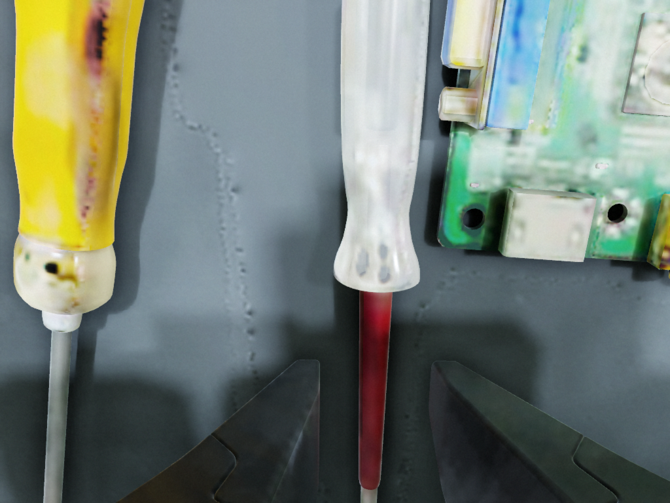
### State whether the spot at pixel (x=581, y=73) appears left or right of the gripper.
right

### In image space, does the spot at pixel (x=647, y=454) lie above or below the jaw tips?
below

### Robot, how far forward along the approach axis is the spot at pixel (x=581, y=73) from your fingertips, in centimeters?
~0.8 centimeters

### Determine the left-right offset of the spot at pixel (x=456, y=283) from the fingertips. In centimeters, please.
1.6 centimeters to the right

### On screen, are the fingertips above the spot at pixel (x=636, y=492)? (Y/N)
Y

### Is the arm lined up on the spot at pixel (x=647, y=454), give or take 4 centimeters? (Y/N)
N

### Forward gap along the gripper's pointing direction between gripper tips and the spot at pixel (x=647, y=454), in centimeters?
~1.2 centimeters

